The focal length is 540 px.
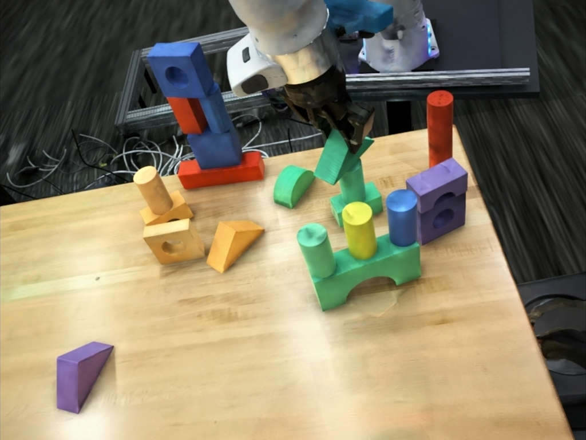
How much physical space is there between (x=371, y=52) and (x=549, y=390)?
0.842 m

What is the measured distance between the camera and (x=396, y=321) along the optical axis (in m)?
0.739

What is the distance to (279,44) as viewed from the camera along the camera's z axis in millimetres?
550

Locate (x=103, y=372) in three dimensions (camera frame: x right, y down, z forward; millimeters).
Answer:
(-274, 220, 780)

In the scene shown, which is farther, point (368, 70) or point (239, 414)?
point (368, 70)

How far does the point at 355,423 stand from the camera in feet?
2.174

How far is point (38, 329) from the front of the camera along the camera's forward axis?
85.3 cm

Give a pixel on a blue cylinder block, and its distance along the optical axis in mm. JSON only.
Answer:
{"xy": [406, 229], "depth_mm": 692}

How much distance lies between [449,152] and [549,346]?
59.3 cm

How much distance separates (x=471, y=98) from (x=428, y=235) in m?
0.528

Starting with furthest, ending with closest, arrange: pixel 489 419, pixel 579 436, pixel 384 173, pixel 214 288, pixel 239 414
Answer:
pixel 579 436, pixel 384 173, pixel 214 288, pixel 239 414, pixel 489 419

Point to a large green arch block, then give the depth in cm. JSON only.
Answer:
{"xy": [399, 257], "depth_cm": 72.6}

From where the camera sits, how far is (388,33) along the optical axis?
1161 mm

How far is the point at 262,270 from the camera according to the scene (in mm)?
840

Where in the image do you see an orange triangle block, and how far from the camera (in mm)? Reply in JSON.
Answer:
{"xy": [235, 243], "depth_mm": 844}

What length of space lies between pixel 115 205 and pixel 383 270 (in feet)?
1.751

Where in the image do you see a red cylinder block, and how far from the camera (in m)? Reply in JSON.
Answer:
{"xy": [444, 117], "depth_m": 0.787}

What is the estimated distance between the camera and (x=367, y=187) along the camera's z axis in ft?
2.809

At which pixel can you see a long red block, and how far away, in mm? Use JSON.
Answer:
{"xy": [253, 160], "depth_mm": 949}

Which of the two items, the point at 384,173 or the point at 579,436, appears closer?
the point at 384,173

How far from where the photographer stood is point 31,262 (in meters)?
0.951

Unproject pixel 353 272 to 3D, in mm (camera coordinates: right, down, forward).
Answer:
(81, 70, 721)
